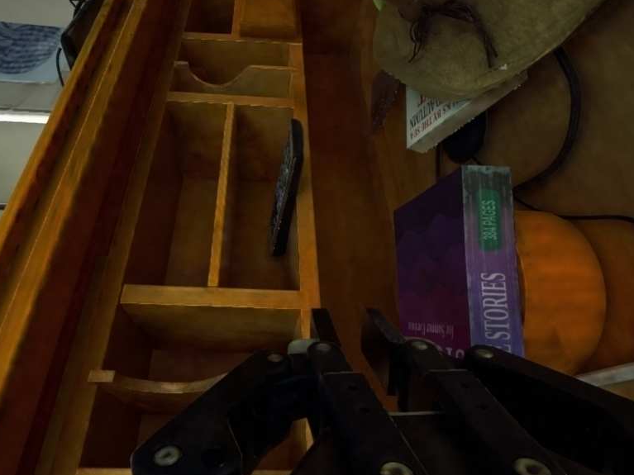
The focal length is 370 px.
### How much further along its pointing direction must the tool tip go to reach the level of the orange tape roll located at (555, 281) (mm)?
40

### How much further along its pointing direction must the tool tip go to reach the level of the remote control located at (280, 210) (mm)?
249

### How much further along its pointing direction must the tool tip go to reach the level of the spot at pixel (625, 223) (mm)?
37

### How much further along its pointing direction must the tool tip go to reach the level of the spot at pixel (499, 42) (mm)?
125

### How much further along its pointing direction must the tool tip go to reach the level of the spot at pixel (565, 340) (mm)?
35

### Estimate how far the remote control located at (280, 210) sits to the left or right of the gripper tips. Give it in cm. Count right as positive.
-1.3

